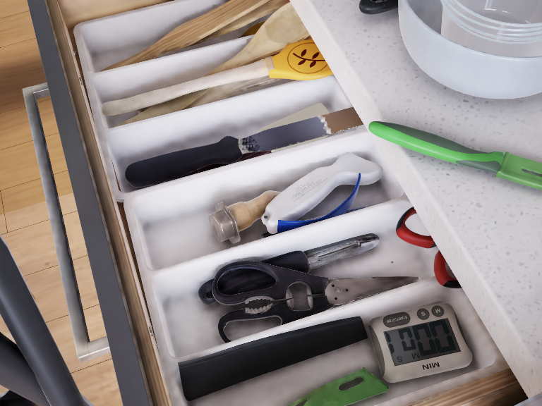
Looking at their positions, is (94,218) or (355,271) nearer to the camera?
(94,218)

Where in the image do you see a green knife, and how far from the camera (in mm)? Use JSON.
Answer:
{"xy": [412, 134], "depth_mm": 538}

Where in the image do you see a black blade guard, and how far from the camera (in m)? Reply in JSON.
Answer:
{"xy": [215, 366], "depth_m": 0.567}

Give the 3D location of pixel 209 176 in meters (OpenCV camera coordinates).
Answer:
(-0.063, -0.028, 0.676)

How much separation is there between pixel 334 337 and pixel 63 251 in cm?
26.0

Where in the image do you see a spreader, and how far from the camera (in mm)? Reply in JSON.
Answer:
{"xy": [303, 129], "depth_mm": 716}

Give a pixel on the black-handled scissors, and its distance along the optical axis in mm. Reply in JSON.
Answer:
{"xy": [286, 278], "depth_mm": 628}

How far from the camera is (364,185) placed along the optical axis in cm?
71.7

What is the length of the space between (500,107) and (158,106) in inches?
15.20

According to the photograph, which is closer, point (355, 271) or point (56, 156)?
point (355, 271)

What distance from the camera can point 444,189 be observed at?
52.3cm

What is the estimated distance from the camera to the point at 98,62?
0.842m

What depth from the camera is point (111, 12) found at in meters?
0.826

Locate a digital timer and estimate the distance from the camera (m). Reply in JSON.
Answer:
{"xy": [408, 338], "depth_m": 0.600}

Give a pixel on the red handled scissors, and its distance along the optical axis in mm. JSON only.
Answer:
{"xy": [406, 237], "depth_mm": 600}

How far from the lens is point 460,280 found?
0.513 metres

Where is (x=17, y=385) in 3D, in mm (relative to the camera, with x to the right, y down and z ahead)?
(-32, 23, 83)

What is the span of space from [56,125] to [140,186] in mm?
1173

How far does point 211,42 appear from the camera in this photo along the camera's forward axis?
0.856 meters

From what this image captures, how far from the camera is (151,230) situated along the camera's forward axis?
693 mm

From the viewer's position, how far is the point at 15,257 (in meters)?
1.550

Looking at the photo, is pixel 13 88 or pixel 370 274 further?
pixel 13 88

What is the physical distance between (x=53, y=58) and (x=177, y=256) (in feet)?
0.817
